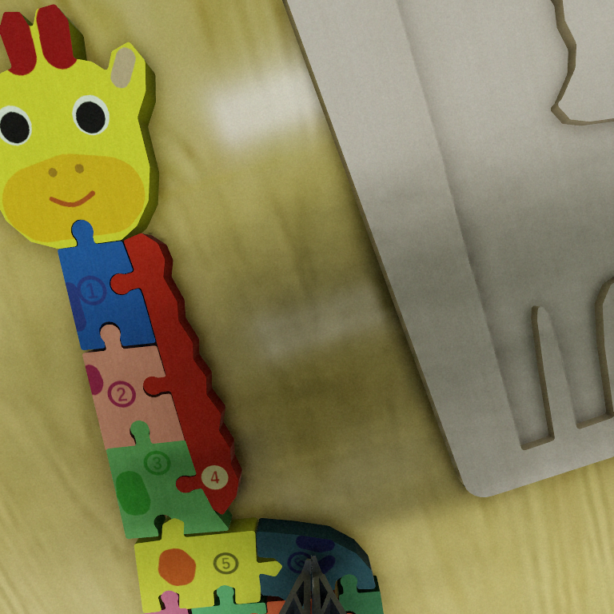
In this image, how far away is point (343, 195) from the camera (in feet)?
0.325

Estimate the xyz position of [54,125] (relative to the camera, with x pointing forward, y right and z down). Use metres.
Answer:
(0.090, -0.081, -0.058)

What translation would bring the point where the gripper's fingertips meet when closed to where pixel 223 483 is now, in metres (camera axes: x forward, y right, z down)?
(0.002, -0.034, -0.021)

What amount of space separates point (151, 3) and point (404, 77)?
0.279 ft

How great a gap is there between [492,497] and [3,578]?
213 mm

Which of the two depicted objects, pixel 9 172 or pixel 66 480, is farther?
pixel 66 480

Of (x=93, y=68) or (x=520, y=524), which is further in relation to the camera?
(x=520, y=524)

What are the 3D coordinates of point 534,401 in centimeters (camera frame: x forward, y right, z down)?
(10.8, 8.8, 3.6)

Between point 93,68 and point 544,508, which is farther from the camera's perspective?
point 544,508

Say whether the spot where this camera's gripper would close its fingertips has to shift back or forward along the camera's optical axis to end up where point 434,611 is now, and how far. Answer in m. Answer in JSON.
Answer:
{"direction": "forward", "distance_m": 0.019}

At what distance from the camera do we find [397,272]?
97 millimetres

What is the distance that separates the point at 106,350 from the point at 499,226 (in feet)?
0.480

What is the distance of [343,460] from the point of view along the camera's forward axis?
11.4 centimetres

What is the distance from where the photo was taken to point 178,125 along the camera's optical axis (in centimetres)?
9.6

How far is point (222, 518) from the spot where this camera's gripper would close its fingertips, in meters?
0.036

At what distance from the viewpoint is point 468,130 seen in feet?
0.307

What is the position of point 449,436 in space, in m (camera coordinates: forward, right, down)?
(0.106, 0.054, 0.050)

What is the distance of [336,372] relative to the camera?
0.356ft

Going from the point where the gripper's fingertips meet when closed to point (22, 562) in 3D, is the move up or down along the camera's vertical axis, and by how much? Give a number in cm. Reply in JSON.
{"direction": "down", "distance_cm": 2.0}

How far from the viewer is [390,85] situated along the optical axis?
8.9 centimetres

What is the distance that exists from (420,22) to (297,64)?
4.0cm

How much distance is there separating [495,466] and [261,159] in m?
0.144

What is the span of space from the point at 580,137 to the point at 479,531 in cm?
15.6

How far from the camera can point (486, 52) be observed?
0.296 feet

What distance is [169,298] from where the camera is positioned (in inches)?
3.85
